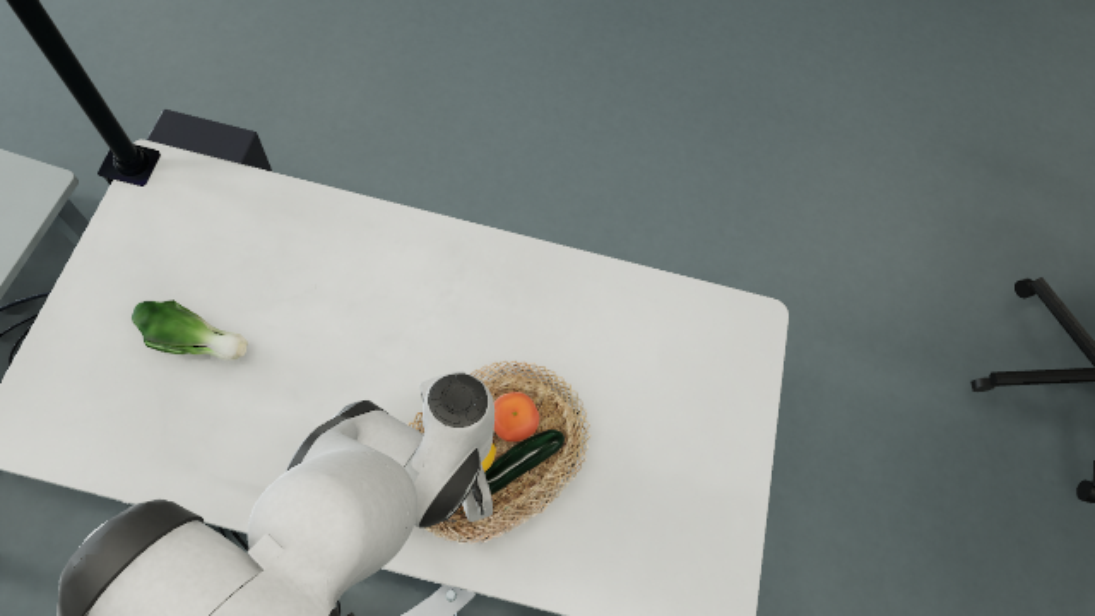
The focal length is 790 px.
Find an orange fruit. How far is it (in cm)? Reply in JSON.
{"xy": [512, 416], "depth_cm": 120.3}
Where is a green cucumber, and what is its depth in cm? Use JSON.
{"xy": [500, 471], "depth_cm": 117.7}
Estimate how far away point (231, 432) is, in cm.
121.3
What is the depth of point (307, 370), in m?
1.264
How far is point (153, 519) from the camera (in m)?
0.542
